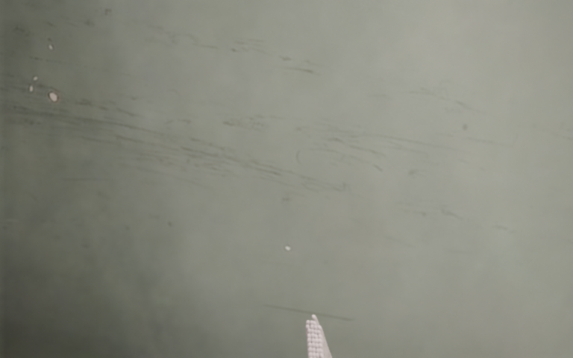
Question: Compute the norm of the vector from the spot at (392, 29) to the basting brush at (315, 351).
Answer: ~59.1 cm

Question: Compute the norm of the vector from the spot at (268, 180) to the spot at (57, 325).
Answer: ~36.0 cm

Question: Compute the norm of the vector from the spot at (41, 184) to the spot at (550, 92).
Answer: ~63.6 cm

Question: Compute the norm of the vector from the spot at (486, 83) to the spot at (554, 54).
Answer: ~8.3 cm

Question: Of the two, the basting brush at (315, 351) and the spot at (41, 184), which one is farther back?
Answer: the spot at (41, 184)

Question: Checking: how far is the spot at (486, 83) from my camera right now?
Answer: ~72.1 cm

Question: What's the depth of the spot at (268, 180) in this frame?
Answer: ~76.4 cm

